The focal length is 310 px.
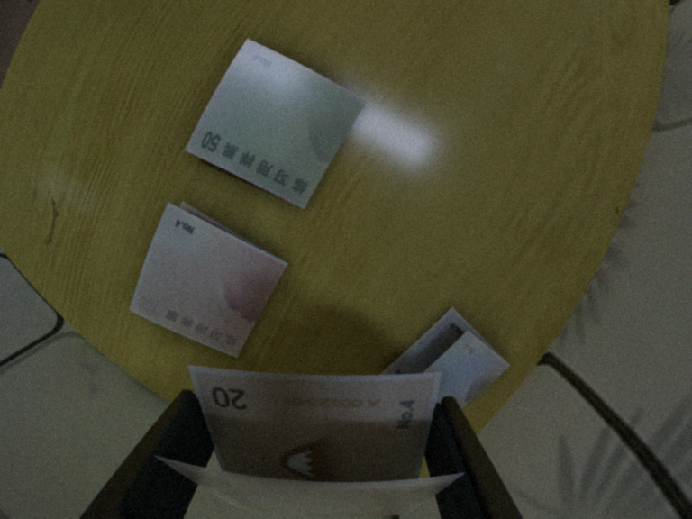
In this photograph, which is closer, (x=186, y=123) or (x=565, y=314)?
(x=186, y=123)

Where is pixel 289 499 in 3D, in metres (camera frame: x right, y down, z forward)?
(-0.015, 0.065, 0.064)

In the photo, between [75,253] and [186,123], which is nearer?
[186,123]

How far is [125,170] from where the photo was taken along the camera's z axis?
16.2cm

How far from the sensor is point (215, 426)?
77mm

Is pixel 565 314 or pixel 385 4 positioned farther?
pixel 565 314

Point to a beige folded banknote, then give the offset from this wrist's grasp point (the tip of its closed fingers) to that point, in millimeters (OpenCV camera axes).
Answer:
(295, 442), offset (-5, 4, -2)

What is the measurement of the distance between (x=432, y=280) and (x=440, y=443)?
0.12 metres

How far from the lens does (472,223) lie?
0.540 ft

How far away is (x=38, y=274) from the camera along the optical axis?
0.18 metres

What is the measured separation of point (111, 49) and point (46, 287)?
0.21 metres

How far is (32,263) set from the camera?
18.0 cm

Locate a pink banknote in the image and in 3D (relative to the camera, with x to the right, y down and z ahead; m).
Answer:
[218, 305], at (-0.075, 0.027, 0.168)

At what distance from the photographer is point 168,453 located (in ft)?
0.18

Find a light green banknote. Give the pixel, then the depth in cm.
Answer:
(283, 112), 14.3 cm

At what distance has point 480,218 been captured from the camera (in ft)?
0.54

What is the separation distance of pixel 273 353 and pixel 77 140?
218mm

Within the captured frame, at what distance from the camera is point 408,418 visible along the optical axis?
75mm

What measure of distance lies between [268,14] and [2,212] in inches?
12.80

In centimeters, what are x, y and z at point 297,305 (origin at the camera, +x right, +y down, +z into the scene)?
(-2.8, 2.7, 17.8)
